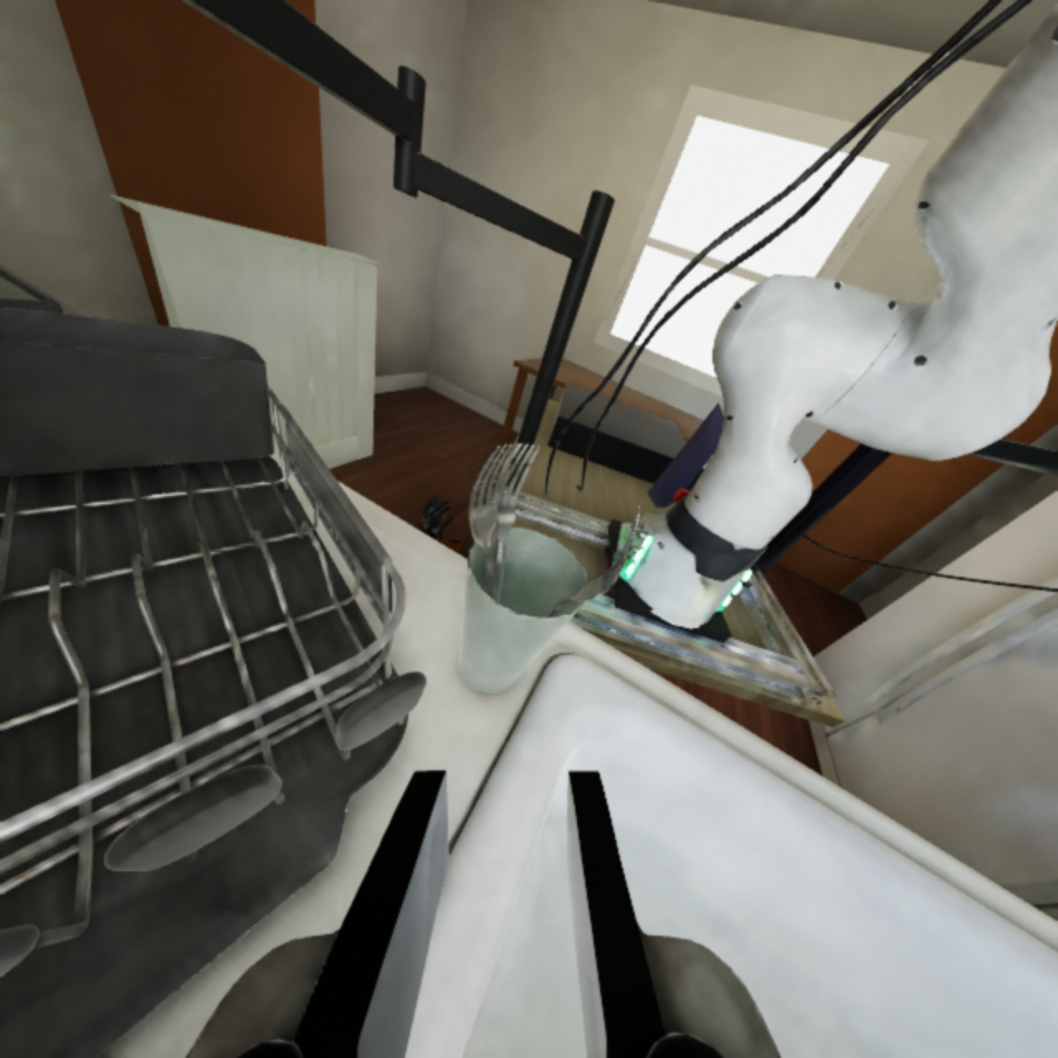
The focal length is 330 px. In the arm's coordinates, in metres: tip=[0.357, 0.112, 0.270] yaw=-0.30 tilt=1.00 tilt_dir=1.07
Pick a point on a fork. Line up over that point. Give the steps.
Fork: at (508, 498)
Going straight down, the gripper lands at: (417, 902)
Offset right in the image ≈ 0.002 m
Offset up in the image ≈ 0.196 m
Image right, in the arm's axes = (cos(yaw), sin(yaw)) = (cos(-0.30), sin(-0.30)) = (0.955, -0.296)
Image up, in the arm's axes = (-sin(yaw), cos(yaw)) = (0.296, 0.955)
Move = offset right · image right + offset up · image up = 0.002 · (0.955, -0.296) + 0.196 · (0.296, 0.955) = (0.060, 0.187) m
Target = tip + move = (0.357, 0.112) + (0.060, 0.187) = (0.417, 0.299) m
Distance to move = √(0.060² + 0.187²) = 0.196 m
Lined up before moving (within 0.02 m)? 0.196 ≥ 0.02, so no
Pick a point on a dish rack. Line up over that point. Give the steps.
Dish rack: at (189, 815)
Going straight down, the gripper lands at: (417, 902)
Offset right in the image ≈ -0.081 m
Offset up in the image ≈ 0.005 m
Image right, in the arm's axes = (cos(yaw), sin(yaw)) = (cos(-0.30), sin(-0.30)) = (0.955, -0.296)
Image up, in the arm's axes = (-sin(yaw), cos(yaw)) = (0.296, 0.955)
Move = offset right · image right + offset up · image up = -0.081 · (0.955, -0.296) + 0.005 · (0.296, 0.955) = (-0.076, 0.029) m
Target = tip + move = (0.357, 0.112) + (-0.076, 0.029) = (0.281, 0.141) m
Distance to move = √((-0.076)² + 0.029²) = 0.081 m
Lined up before moving (within 0.02 m)? 0.081 ≥ 0.02, so no
